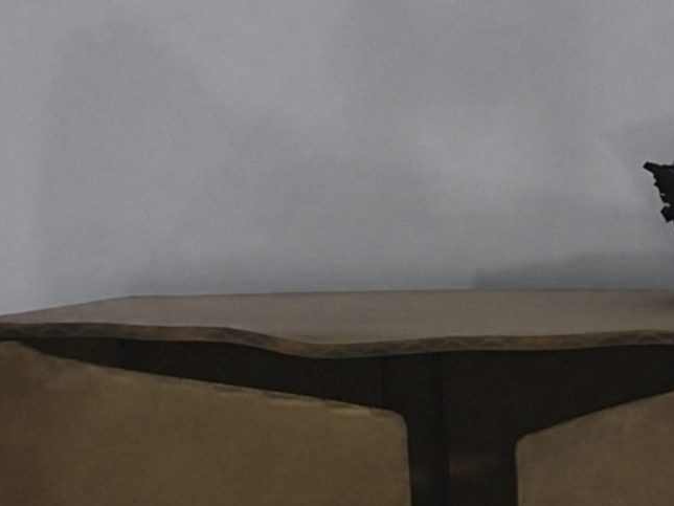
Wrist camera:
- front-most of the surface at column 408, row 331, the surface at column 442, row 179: the surface at column 408, row 331
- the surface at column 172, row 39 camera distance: 204 mm
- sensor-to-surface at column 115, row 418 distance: 119 mm
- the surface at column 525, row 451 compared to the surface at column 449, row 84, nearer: the surface at column 525, row 451
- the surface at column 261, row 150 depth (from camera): 203 mm
